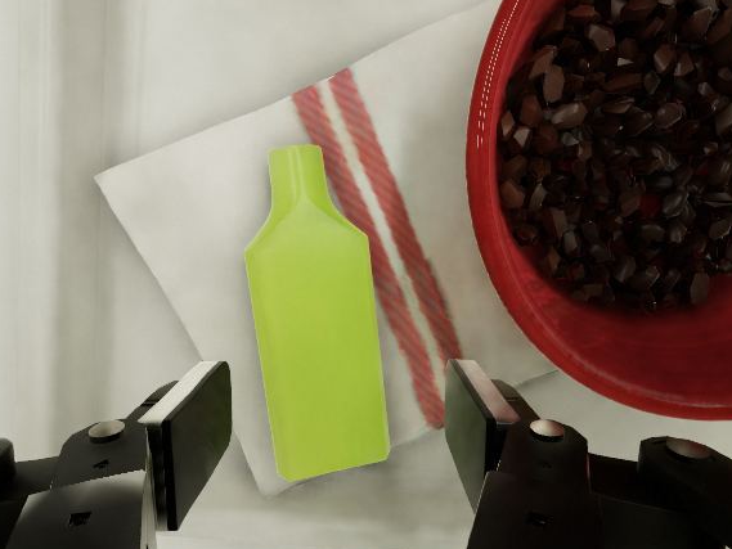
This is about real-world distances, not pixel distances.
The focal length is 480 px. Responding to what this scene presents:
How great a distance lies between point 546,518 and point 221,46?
0.18 meters

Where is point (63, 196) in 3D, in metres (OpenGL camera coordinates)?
(-0.100, 0.026, -0.158)

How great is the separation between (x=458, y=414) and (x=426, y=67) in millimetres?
124

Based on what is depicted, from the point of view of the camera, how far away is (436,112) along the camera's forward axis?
17.6 cm

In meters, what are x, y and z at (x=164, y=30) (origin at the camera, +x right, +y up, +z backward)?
(-0.071, 0.086, -0.169)

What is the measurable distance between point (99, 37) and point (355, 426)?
157mm

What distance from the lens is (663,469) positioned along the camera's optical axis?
69 mm

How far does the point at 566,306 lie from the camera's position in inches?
6.65

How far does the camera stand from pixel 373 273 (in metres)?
0.19

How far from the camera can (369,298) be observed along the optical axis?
16.5cm

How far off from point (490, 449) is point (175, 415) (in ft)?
0.19

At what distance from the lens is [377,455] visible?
173 mm

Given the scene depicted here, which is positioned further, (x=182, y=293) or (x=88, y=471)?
(x=182, y=293)

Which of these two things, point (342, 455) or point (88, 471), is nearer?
point (88, 471)

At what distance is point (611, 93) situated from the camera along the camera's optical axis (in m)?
0.16

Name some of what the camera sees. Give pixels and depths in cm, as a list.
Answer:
- green bottle (347,421): 16.9 cm

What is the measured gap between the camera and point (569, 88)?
16.2cm
